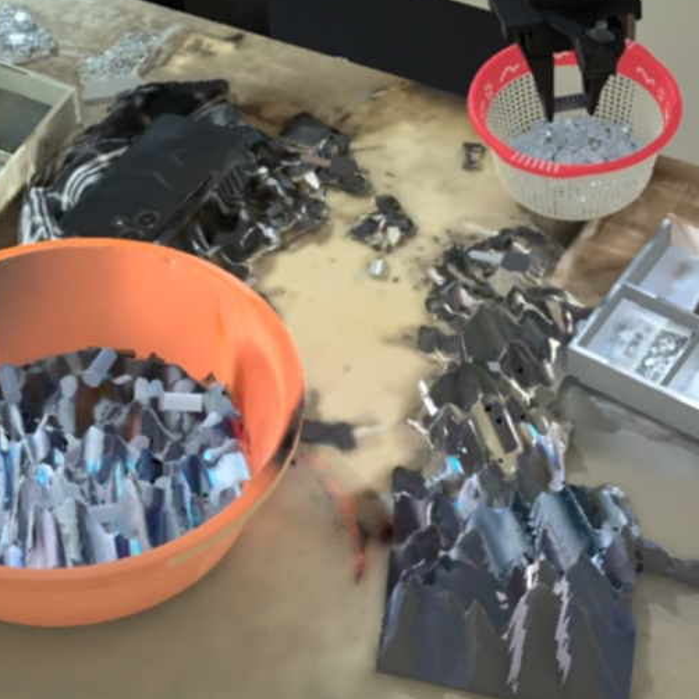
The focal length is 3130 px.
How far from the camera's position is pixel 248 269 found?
7.629 feet

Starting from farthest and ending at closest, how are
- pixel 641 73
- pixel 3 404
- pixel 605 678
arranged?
1. pixel 641 73
2. pixel 3 404
3. pixel 605 678

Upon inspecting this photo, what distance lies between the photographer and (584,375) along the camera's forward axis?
2.228 m

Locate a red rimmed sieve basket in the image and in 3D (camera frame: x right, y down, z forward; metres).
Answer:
(643, 64), at (0.223, -0.215, 2.367)

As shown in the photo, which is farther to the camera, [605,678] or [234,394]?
[234,394]

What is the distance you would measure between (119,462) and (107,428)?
6.1cm

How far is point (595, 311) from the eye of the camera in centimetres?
224.3

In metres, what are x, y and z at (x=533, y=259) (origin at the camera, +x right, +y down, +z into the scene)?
(0.137, -0.066, 2.316)

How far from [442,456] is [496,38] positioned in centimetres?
132.5

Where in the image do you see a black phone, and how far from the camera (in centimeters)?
[158, 162], 235.8 centimeters

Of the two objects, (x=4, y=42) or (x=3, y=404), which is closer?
(x=3, y=404)

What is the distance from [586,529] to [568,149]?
38.0 centimetres

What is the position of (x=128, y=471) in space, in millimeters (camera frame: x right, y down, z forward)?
(-150, 83, 2123)

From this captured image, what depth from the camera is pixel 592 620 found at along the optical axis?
204.8 centimetres

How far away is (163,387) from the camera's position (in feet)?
7.293

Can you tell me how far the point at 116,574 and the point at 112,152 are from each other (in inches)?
18.11

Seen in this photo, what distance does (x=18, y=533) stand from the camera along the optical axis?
2.110 meters

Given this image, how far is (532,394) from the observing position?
2217 millimetres

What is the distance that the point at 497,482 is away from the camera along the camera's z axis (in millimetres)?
2167
